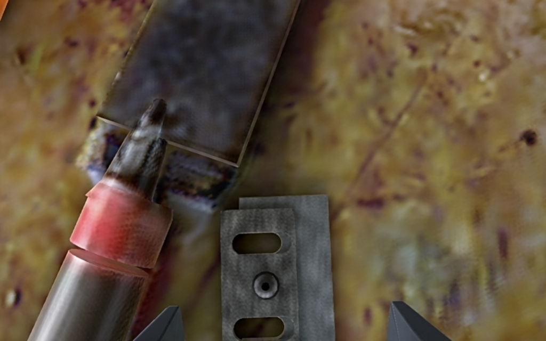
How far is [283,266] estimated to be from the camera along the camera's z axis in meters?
0.140

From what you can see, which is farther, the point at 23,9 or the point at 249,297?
the point at 23,9

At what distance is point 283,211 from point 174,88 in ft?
0.169

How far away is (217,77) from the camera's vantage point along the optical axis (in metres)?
0.138

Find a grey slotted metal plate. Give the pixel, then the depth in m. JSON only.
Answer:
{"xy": [254, 289], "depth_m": 0.138}

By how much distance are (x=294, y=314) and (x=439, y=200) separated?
60 millimetres

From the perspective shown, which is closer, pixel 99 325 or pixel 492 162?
pixel 99 325

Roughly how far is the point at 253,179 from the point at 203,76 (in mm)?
37

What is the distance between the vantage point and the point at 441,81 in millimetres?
153

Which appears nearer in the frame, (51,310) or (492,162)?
(51,310)

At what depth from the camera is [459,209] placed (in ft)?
0.479

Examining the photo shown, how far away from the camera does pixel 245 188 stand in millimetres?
148

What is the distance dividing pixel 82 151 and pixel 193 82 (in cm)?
4.7

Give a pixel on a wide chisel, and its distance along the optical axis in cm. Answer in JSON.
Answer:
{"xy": [192, 86], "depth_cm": 13.8}

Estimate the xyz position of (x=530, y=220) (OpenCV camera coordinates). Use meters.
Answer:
(0.084, 0.016, 0.145)

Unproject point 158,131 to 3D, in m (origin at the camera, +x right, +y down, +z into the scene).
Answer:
(-0.034, -0.012, 0.133)

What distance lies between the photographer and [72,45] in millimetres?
157

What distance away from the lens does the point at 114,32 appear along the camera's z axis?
15.7 centimetres

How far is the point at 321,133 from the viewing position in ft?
0.494
